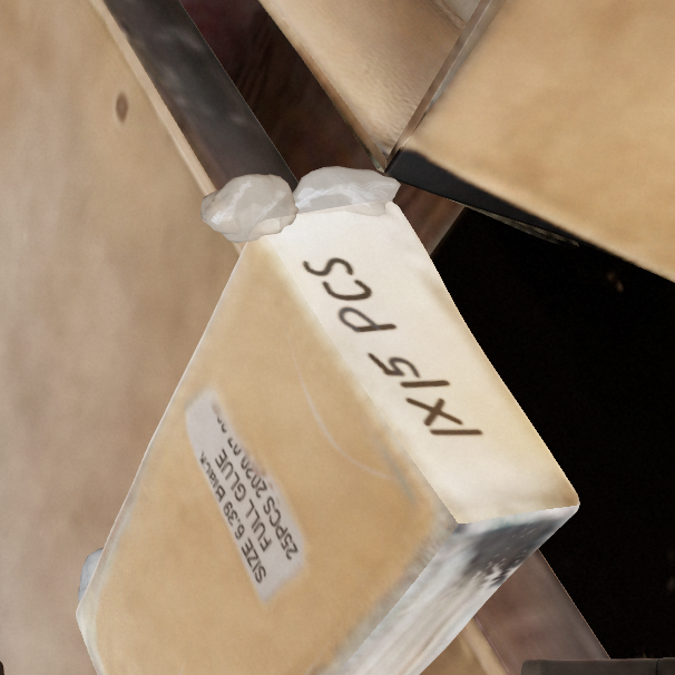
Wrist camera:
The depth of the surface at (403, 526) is 230 mm.
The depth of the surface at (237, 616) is 285 mm.
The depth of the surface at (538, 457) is 245 mm.
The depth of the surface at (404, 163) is 340 mm.
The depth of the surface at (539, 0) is 313 mm.
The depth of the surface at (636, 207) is 342 mm.
